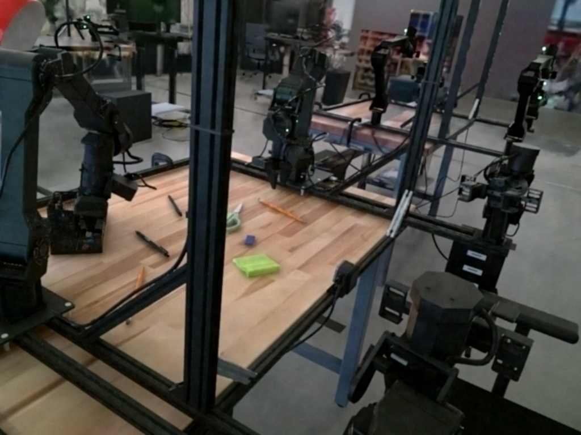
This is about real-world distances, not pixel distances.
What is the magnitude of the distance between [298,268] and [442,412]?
0.643 metres

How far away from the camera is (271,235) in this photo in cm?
114.9

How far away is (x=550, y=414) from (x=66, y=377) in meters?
1.879

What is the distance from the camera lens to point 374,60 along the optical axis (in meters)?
2.286

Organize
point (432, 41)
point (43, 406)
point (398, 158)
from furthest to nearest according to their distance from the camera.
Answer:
1. point (398, 158)
2. point (432, 41)
3. point (43, 406)

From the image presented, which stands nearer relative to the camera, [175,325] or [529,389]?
[175,325]

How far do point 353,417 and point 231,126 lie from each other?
0.325m

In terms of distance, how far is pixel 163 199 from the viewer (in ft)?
4.185

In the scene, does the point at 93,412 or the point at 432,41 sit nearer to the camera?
the point at 93,412

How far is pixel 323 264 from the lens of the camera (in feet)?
3.439

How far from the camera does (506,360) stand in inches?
20.14

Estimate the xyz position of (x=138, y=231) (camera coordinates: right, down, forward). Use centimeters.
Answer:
(-35.2, 3.2, 106.6)

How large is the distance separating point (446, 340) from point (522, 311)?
80.7 centimetres

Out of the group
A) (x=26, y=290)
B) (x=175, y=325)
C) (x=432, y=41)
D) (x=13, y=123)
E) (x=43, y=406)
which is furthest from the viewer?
(x=432, y=41)

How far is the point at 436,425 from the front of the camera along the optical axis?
0.376m

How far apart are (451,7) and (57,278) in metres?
1.052

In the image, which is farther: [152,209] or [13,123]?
[152,209]

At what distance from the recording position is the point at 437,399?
1.312 feet

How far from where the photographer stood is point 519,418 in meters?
1.080

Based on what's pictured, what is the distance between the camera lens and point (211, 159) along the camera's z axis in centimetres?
47.1

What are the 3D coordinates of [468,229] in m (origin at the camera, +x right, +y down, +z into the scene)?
(0.499, 0.033, 1.289)

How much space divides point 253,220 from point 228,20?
83.1 centimetres

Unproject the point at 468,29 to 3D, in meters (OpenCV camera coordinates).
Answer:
(0.829, -0.877, 2.148)
